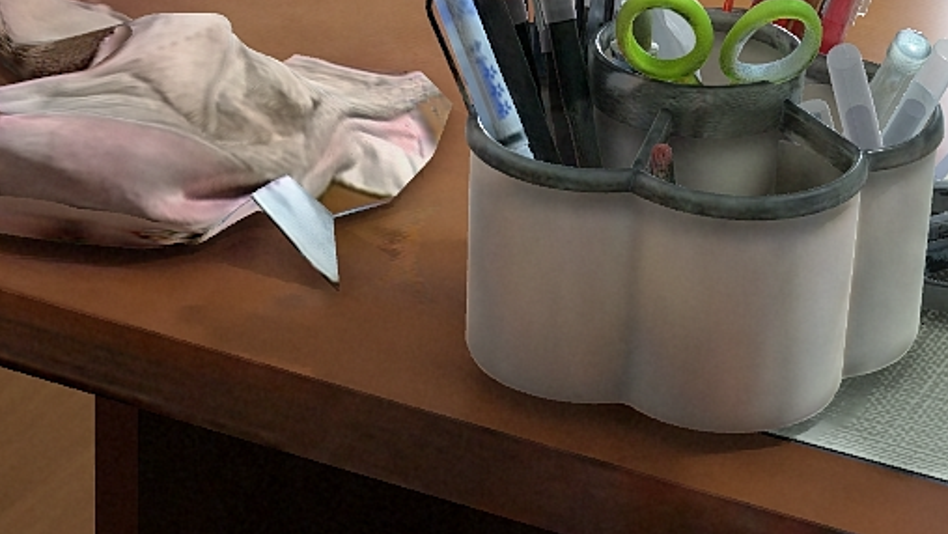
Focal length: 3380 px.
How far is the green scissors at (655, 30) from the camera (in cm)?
105.8
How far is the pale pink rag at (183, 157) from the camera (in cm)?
120.1
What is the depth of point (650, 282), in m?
1.04
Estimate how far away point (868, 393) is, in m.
1.09
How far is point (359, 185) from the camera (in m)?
1.19
